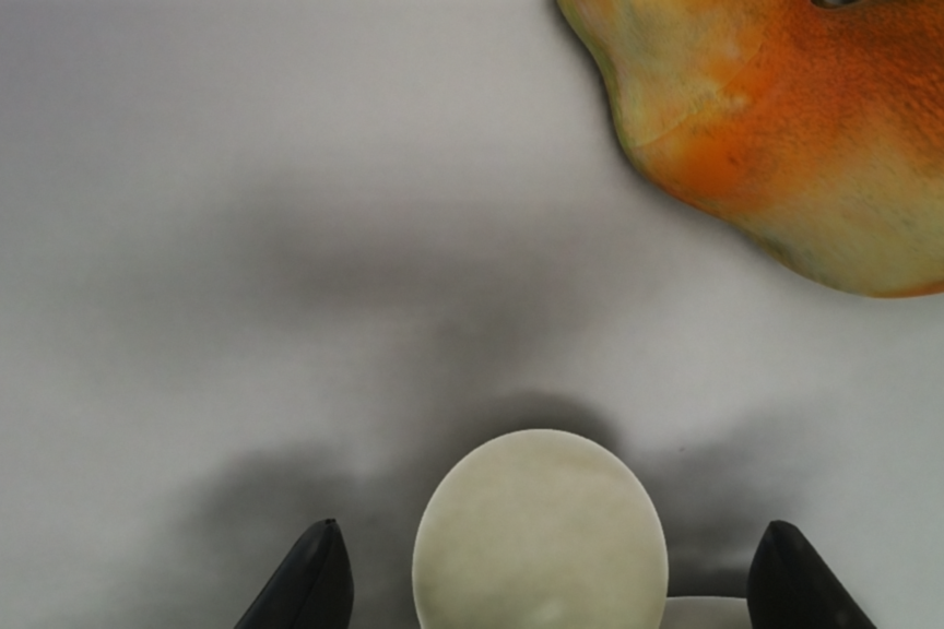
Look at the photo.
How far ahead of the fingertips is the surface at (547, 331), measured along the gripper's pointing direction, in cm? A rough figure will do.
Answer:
2 cm.
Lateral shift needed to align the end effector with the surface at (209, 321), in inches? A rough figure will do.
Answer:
Left 2 in.
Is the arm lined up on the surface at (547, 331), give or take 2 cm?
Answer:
Nope.
